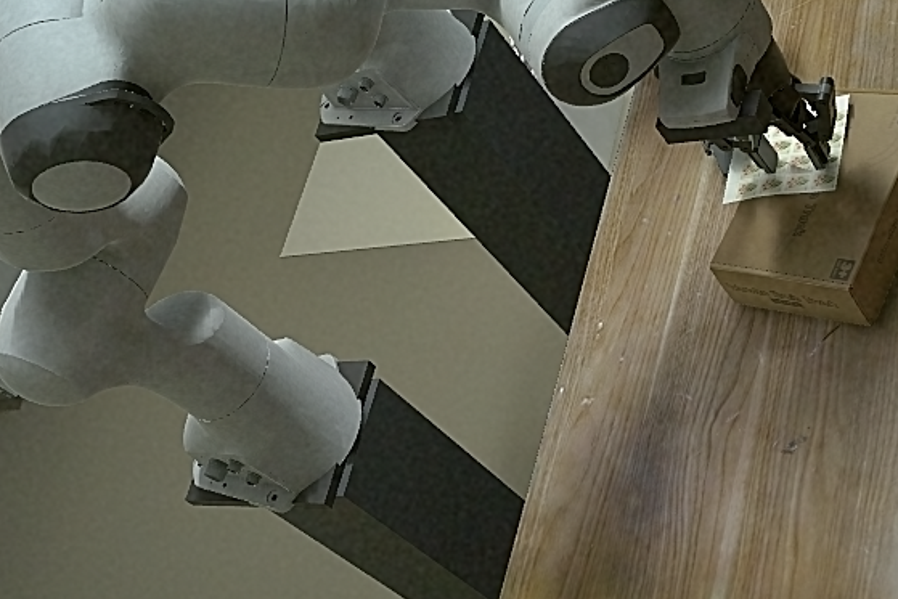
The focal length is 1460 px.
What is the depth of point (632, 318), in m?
1.444
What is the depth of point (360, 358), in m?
2.903
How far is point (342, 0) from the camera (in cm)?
100.9
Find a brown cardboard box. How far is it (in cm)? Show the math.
Pixel: (832, 240)
Edges: (785, 311), (877, 88)
Size in pixels = sqrt((877 - 785)**2 + (311 - 88)**2) = 241 px
Physical size ~ 22.1 cm
Distance = focal length * physical size / size in pixels = 1460 * 22.1 / 241 = 133.9 cm
